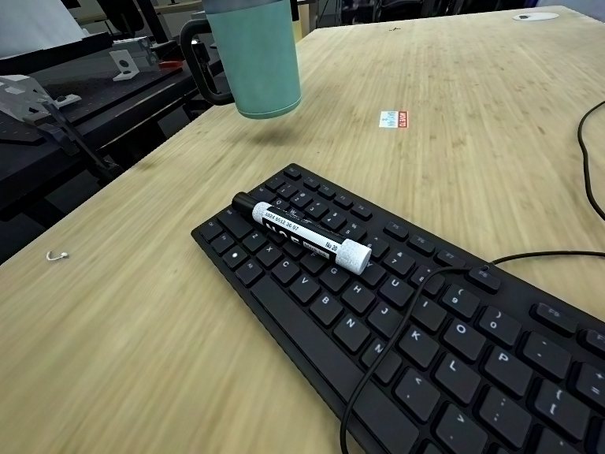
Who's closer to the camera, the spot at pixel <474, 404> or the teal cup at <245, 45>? The spot at pixel <474, 404>
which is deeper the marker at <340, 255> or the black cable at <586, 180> The black cable
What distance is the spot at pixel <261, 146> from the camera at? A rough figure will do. 12 in
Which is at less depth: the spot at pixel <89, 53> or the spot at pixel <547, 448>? The spot at pixel <547, 448>
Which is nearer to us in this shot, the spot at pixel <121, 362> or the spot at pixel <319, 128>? The spot at pixel <121, 362>
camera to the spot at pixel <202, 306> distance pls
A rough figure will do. 7 in
